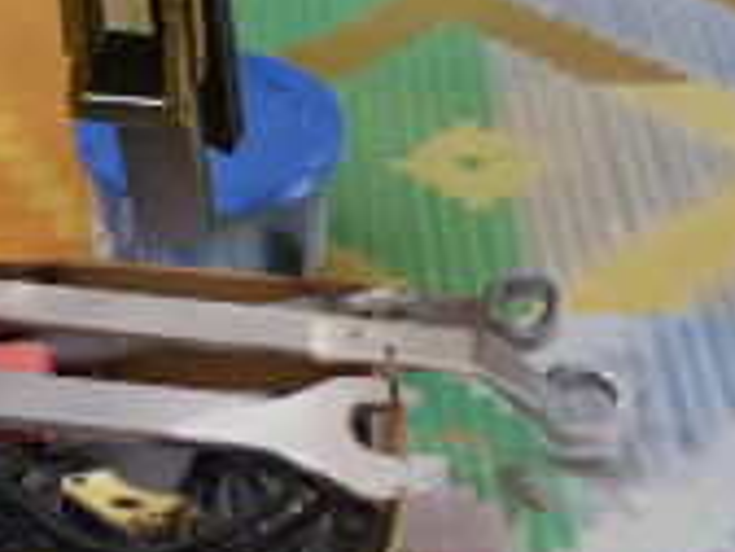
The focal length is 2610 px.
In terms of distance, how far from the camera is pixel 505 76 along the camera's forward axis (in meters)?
1.097

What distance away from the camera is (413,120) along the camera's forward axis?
106.6 centimetres

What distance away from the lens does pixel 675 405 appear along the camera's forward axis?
0.924m

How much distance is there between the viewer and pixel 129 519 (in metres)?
0.732

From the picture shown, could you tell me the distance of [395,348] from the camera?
2.600 ft

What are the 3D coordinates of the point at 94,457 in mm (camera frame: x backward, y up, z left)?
(-820, -57, 86)

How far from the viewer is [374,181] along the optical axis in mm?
1030

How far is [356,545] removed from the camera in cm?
74.6

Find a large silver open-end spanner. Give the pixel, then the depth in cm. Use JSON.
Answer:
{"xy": [325, 435], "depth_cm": 76.0}

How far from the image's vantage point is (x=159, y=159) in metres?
0.727

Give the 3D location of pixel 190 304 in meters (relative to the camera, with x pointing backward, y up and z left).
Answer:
(-0.803, -0.009, 0.055)
